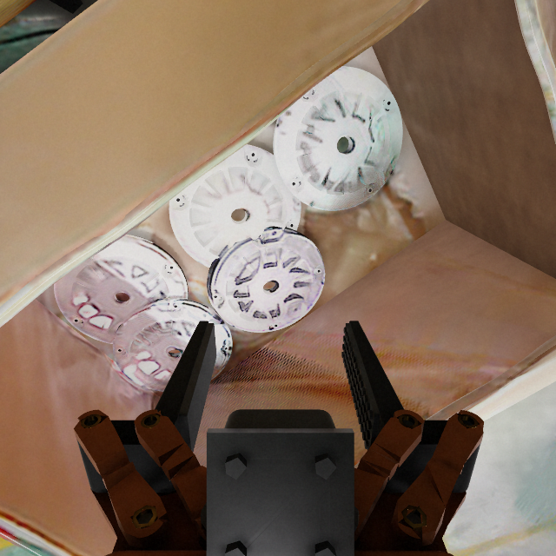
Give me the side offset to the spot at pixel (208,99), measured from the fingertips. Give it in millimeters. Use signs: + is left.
+35
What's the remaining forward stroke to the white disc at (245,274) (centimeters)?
22.2
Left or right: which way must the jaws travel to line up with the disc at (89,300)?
left
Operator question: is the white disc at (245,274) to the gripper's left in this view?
Yes.
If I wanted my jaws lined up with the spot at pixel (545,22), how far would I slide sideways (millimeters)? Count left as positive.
-137
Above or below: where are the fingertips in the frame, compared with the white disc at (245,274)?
Below.
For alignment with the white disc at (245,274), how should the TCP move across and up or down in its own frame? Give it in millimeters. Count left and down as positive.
+37, +64
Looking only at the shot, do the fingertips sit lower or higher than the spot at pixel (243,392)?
Higher.
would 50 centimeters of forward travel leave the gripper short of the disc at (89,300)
No.
